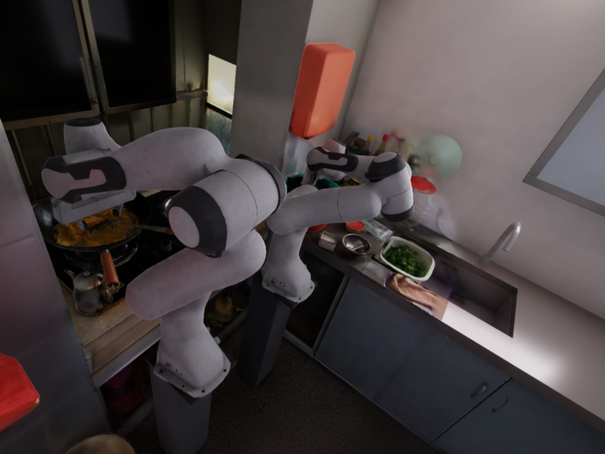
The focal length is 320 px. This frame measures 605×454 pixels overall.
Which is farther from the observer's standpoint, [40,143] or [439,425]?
[439,425]

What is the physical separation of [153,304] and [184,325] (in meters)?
0.166

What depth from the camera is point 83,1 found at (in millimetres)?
1006

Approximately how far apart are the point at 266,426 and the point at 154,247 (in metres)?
1.020

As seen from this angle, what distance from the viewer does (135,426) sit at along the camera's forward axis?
4.763 ft

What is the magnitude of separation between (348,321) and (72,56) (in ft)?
4.974

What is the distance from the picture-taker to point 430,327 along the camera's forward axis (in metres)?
1.345

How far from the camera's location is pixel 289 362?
184.7cm

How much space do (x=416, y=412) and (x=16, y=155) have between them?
6.544ft

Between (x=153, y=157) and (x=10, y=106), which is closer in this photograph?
(x=153, y=157)

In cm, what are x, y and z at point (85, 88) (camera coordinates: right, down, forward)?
(-75.0, -47.8, 111.8)

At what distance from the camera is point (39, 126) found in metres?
1.116

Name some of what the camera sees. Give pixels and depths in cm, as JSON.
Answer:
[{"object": "black wok", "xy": [45, 218], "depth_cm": 109.1}, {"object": "metal pot", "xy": [95, 290], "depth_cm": 96.3}, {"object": "seasoning box", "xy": [331, 240], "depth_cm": 143.4}, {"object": "steel bowl", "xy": [353, 239], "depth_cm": 146.9}, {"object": "spatula", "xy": [155, 229], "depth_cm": 109.0}]

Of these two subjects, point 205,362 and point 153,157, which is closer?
point 153,157

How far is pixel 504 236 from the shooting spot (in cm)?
148.4

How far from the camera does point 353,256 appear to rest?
54.69 inches

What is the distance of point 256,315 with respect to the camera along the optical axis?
1395 millimetres

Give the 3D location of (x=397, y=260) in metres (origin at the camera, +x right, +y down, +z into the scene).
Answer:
(0.449, 0.161, 1.529)
